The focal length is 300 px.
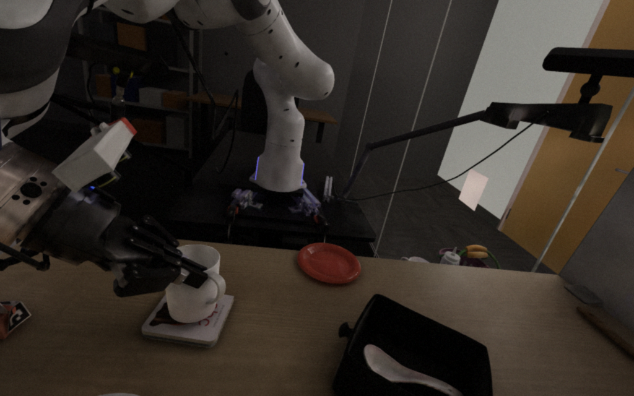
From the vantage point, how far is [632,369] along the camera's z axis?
19.76 inches

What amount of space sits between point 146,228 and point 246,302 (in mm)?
201

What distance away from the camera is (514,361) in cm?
47.1

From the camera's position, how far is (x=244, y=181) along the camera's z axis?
93.3 centimetres

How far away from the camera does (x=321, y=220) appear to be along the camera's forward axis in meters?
0.854

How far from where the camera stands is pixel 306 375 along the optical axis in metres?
0.388

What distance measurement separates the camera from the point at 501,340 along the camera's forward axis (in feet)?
1.670

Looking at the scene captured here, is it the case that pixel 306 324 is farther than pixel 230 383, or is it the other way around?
pixel 306 324

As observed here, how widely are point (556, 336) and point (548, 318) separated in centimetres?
5.0

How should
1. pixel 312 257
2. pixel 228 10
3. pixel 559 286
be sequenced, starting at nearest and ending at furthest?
pixel 228 10, pixel 312 257, pixel 559 286

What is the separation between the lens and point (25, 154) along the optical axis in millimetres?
264

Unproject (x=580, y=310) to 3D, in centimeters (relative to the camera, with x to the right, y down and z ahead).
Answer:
(55.3, 23.7, 62.0)

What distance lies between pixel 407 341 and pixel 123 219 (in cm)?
43.0

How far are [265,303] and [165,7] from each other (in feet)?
1.531

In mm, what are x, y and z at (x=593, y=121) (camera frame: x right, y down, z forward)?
(503, -139, 538)

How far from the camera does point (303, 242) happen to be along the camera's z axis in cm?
207.4

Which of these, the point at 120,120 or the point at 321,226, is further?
the point at 321,226
